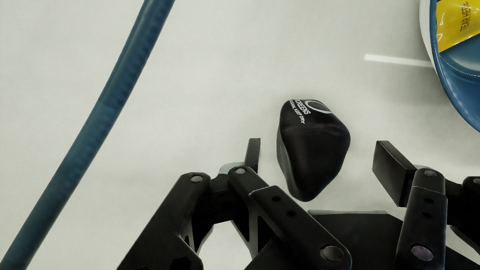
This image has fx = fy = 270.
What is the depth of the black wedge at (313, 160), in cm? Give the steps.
Actual size: about 6.8 cm
Endpoints: (313, 99), (313, 199)
Size in the image = 199 - 99 = 100 px
Distance from the camera = focal length * actual size / size in the image = 270 * 6.8 / 100 = 18.4 cm
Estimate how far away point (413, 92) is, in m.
0.204
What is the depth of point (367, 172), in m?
0.228
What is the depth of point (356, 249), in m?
0.083
